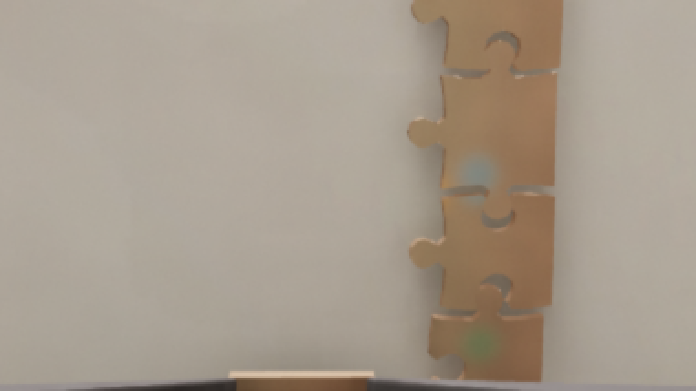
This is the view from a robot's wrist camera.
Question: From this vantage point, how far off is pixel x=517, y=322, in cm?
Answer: I'd say 14.4 centimeters.

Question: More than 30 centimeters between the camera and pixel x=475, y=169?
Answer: No

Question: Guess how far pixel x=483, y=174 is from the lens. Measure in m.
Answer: Maybe 0.139 meters.

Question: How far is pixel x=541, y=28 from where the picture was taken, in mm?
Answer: Roughly 136 millimeters.

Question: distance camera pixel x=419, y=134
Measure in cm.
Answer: Its depth is about 13.8 centimeters.

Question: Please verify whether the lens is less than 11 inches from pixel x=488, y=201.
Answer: Yes

